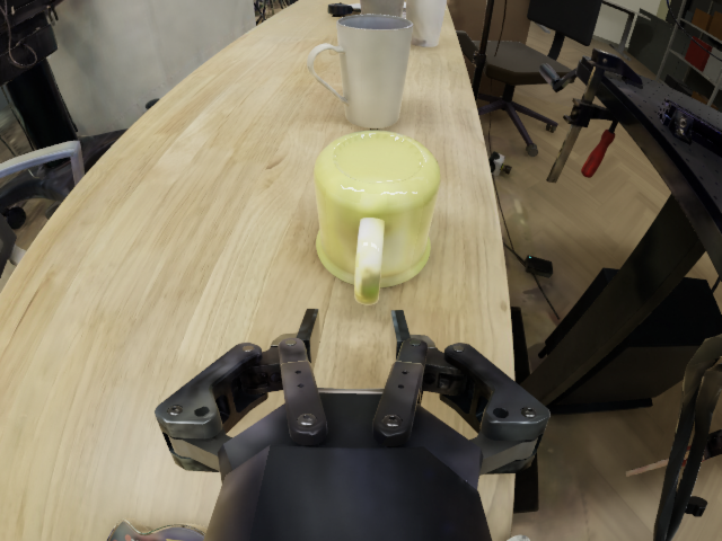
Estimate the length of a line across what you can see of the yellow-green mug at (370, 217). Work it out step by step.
Physical span ≈ 7.9 cm
Opposite edges: (318, 217), (432, 217)
Span in pixels = 432 - 318 = 114 px
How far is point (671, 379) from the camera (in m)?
0.657
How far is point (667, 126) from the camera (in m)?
0.307
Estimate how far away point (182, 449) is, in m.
0.106
